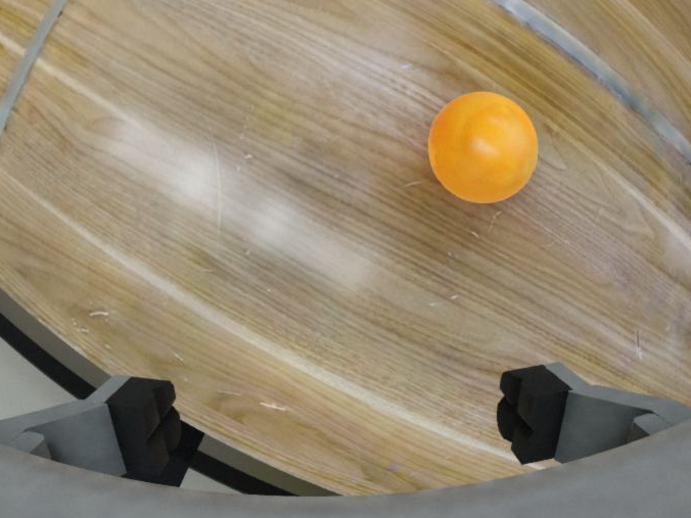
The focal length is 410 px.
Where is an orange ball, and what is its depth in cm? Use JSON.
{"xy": [478, 170], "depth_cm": 23.8}
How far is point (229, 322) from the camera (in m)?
0.312
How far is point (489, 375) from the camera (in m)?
0.325
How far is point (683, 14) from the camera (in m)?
0.302
